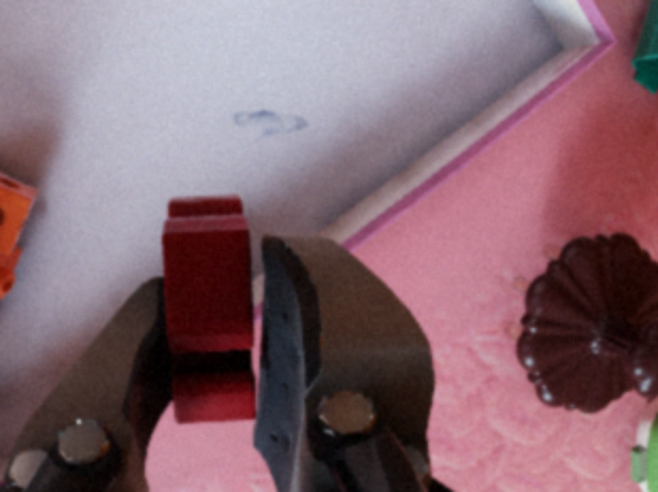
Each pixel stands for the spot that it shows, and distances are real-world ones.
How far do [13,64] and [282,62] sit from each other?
0.298ft

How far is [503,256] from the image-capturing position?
0.218 m

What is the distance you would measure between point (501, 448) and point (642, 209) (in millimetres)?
111

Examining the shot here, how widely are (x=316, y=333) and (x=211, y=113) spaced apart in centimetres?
12.5

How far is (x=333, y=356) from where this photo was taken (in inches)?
3.31

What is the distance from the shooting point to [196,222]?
0.108 m

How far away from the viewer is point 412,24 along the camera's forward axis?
0.646 feet

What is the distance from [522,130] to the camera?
0.694ft

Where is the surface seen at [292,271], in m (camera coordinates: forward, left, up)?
(0.091, 0.005, -0.004)

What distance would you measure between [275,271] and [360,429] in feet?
0.099

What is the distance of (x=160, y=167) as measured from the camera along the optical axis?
7.52 inches

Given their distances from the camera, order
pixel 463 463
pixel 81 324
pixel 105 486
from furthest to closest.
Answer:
pixel 463 463 → pixel 81 324 → pixel 105 486

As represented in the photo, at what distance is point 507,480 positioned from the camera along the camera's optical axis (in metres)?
0.236

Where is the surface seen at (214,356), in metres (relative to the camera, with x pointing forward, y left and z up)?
(0.114, 0.022, -0.022)

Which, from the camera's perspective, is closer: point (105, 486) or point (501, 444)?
point (105, 486)

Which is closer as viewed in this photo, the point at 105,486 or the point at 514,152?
the point at 105,486

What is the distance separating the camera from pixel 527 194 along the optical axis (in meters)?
0.216

